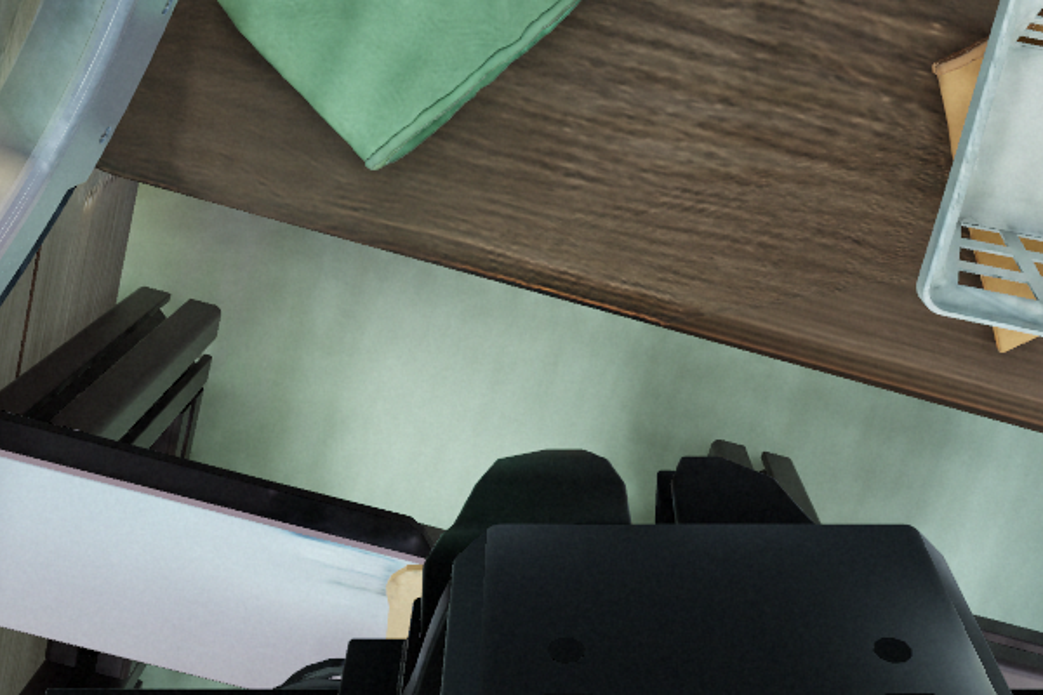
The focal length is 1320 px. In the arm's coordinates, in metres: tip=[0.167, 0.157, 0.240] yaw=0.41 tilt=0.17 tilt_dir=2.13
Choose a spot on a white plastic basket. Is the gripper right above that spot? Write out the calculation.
White plastic basket: at (1014, 120)
Going straight down, the gripper lands at: (584, 143)
Offset right in the picture ≈ 0.141 m
Offset up in the picture ≈ 0.009 m
Picture right, in the arm's axes = (cos(yaw), sin(yaw)) = (cos(0.41), sin(0.41)) = (0.917, 0.399)
Picture up, in the arm's axes = (-sin(yaw), cos(yaw)) = (-0.399, 0.917)
Move = offset right · picture right + offset up · picture up = 0.141 · (0.917, 0.399) + 0.009 · (-0.399, 0.917) = (0.126, 0.065) m
Goal = tip + move = (0.167, 0.157) + (0.126, 0.065) = (0.293, 0.222) m
Distance to move = √(0.126² + 0.065²) = 0.142 m
Lined up (within 0.02 m)? 0.142 ≥ 0.02, so no
